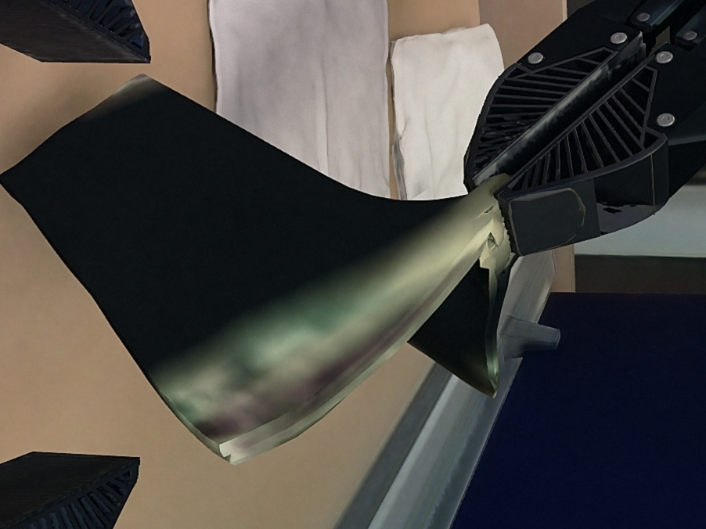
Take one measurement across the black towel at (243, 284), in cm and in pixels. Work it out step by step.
True size ≈ 15.2 cm
Opposite edges: (38, 228), (497, 354)
Size in pixels = √((497 − 38)² + (354 − 228)²) = 476 px
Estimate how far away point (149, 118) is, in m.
0.280
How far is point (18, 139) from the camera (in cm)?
38.2
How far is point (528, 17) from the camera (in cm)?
120.9
